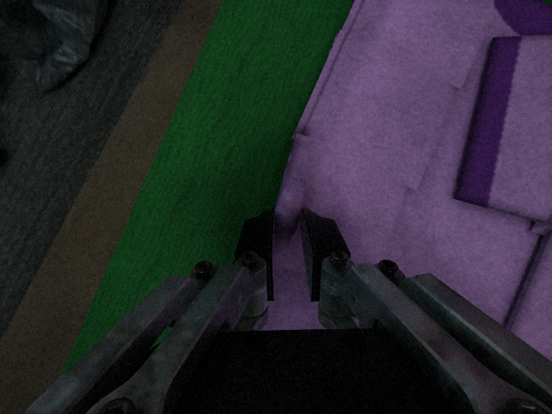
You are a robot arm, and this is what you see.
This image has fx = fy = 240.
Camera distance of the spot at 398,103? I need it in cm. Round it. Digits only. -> 15
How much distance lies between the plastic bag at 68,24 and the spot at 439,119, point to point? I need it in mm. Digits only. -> 438
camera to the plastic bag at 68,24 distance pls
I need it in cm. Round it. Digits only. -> 31
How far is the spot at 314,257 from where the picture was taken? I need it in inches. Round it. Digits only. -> 3
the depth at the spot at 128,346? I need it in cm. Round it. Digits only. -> 4
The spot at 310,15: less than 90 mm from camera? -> nope
